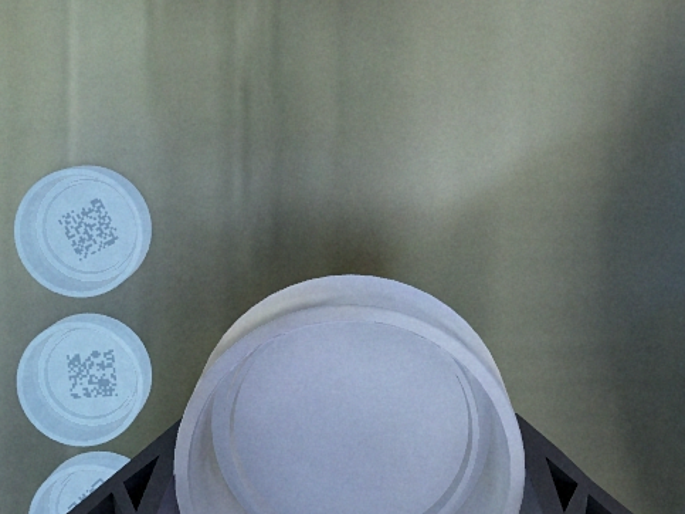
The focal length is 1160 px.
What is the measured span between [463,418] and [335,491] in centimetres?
1.7

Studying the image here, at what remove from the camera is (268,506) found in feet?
0.450

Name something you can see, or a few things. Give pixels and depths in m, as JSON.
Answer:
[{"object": "white bottle cap", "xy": [382, 445], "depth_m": 0.136}]

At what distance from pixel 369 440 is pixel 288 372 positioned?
1.2 centimetres

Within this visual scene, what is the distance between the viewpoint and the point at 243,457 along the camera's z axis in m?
0.136

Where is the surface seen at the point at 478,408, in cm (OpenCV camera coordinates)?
(1.6, 1.7, 13.4)

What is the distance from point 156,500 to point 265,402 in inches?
0.84

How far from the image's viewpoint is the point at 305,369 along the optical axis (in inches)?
5.26

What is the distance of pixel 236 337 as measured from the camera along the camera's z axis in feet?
0.401

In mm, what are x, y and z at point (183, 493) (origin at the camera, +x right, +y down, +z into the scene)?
(-17, 25, 123)

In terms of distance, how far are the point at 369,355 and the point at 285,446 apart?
15 mm

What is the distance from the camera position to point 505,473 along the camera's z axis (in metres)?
0.123

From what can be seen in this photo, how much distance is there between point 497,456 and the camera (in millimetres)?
130

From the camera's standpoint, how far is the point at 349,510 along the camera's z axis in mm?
138

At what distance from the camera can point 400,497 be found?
0.450ft
